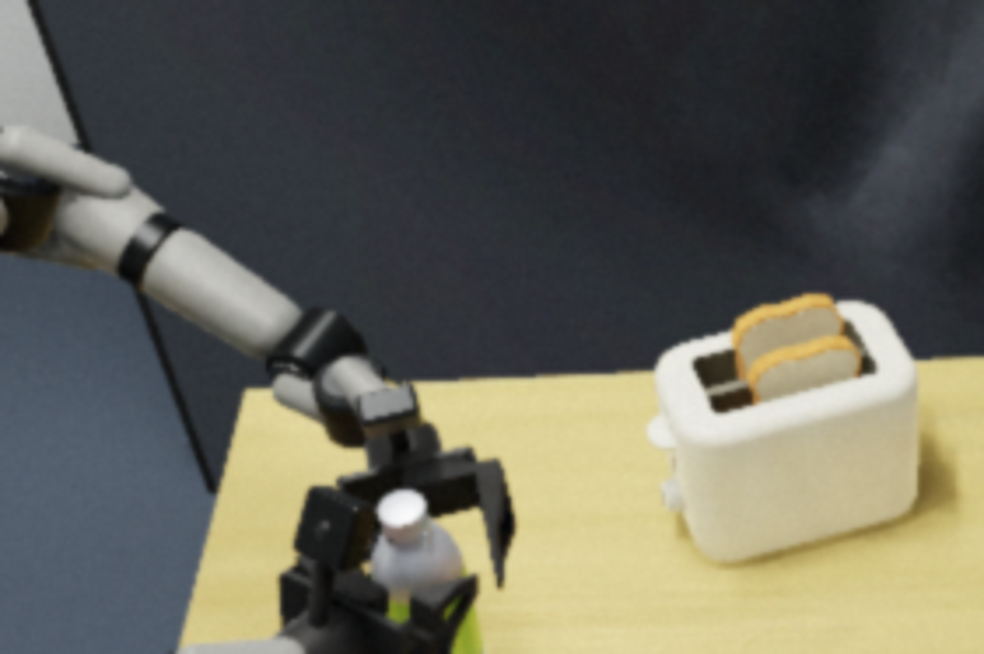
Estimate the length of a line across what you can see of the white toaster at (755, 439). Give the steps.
Actual size ≈ 21.3 cm
Endpoints: (669, 462), (916, 398)
Size in the image = √((916 − 669)² + (462 − 398)²) = 255 px
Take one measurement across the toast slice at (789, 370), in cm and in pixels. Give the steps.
Actual size ≈ 9.3 cm
Endpoints: (750, 381), (857, 353)
Size in the image = √((857 − 750)² + (381 − 353)²) = 111 px
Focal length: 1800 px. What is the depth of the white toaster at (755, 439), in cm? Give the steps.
Depth = focal length × actual size / size in the image = 1800 × 21.3 / 255 = 150.4 cm
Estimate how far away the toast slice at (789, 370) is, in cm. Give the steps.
Depth = focal length × actual size / size in the image = 1800 × 9.3 / 111 = 150.8 cm
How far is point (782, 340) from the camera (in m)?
1.513
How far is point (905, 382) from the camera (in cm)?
148.1
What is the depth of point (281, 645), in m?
1.080
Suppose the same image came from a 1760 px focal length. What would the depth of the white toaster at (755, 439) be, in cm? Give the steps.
Depth = focal length × actual size / size in the image = 1760 × 21.3 / 255 = 147.0 cm
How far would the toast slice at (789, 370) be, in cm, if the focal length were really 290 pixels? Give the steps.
Depth = focal length × actual size / size in the image = 290 × 9.3 / 111 = 24.3 cm
